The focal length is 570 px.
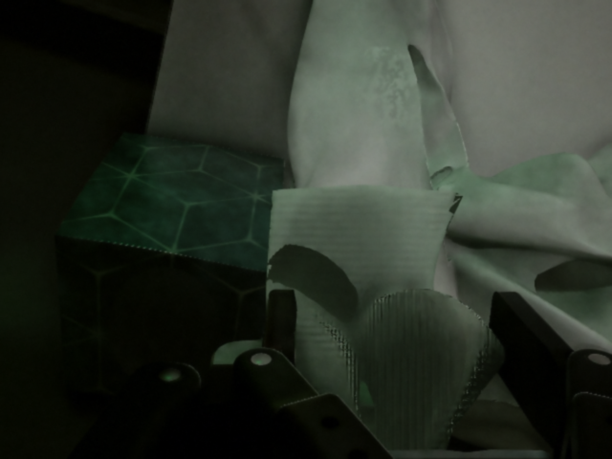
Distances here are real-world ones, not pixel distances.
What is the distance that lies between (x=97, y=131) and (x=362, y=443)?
58.7 centimetres

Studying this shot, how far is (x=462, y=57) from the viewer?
0.357 meters

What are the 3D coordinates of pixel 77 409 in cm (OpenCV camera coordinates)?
(-13.2, 10.5, 33.0)

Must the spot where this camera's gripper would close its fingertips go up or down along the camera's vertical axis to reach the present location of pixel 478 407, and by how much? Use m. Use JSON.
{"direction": "down", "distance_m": 0.077}

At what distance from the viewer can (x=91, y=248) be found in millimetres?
278

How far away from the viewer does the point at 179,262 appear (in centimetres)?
28.3

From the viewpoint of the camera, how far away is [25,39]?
2.467 ft

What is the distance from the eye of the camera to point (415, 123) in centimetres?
32.2

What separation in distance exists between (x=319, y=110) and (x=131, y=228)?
13.3 centimetres

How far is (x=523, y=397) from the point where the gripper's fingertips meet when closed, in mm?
45

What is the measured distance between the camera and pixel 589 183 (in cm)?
27.4

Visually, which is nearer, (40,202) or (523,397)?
(523,397)

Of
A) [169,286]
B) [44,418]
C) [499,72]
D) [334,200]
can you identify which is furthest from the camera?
[499,72]

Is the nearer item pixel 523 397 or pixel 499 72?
pixel 523 397

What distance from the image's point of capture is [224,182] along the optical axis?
34.3 cm

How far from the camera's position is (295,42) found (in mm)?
352

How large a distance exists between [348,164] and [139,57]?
1.977 feet

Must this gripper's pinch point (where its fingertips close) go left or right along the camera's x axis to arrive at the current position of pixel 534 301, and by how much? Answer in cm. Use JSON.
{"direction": "right", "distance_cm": 8.9}

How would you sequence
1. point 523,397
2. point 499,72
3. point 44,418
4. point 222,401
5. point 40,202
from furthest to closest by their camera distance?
point 40,202, point 499,72, point 44,418, point 523,397, point 222,401

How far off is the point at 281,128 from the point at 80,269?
0.532 feet

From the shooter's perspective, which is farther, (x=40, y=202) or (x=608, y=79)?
(x=40, y=202)

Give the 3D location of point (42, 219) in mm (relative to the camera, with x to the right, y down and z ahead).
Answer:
(-213, -8, 460)

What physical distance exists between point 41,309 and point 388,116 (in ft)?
0.856

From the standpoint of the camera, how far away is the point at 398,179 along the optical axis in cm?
33.3

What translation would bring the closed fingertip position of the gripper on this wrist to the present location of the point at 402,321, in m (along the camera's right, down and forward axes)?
(0.002, 0.001, -0.013)

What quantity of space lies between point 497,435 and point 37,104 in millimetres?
554

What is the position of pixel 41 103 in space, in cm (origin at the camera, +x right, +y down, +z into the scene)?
(-28.9, -13.7, 62.1)
